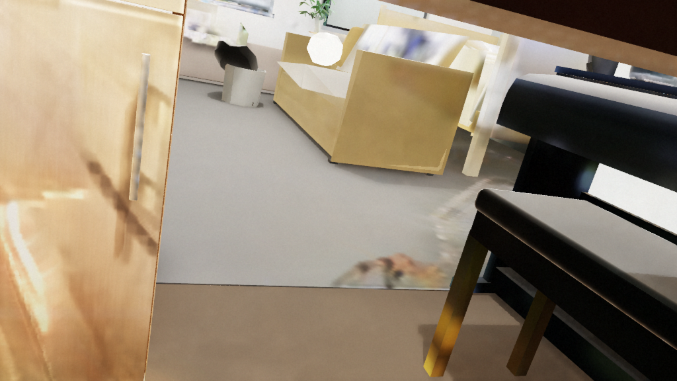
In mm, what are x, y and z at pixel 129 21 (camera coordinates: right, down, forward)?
(-271, -219, 618)

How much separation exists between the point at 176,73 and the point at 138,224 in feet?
0.77

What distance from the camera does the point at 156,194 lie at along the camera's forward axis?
2.324 feet

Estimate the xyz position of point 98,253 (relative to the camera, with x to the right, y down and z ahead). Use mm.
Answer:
(-359, 94, 714)

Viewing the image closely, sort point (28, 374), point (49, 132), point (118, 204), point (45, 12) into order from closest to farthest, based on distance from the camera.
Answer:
point (45, 12)
point (49, 132)
point (118, 204)
point (28, 374)

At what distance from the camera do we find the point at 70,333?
29.34 inches

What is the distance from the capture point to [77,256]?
2.315 ft

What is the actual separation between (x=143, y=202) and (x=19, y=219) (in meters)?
0.16

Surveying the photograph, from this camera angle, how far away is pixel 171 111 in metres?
0.67

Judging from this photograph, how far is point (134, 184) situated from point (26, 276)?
0.22 meters

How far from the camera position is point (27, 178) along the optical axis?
25.49 inches

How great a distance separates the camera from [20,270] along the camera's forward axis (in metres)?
0.69

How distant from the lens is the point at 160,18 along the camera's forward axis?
62.7cm

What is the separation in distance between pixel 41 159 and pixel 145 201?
0.470 feet

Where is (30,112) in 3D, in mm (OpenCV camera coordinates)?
(-401, -102, 620)

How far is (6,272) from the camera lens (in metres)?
0.68

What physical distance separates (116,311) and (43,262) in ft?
0.43

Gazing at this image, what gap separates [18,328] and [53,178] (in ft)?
0.81

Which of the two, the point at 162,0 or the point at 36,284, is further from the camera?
the point at 36,284

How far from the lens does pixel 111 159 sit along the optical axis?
2.202 feet

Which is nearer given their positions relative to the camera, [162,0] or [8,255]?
[162,0]

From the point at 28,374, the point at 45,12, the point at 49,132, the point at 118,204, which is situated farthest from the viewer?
the point at 28,374

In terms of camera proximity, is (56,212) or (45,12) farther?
(56,212)
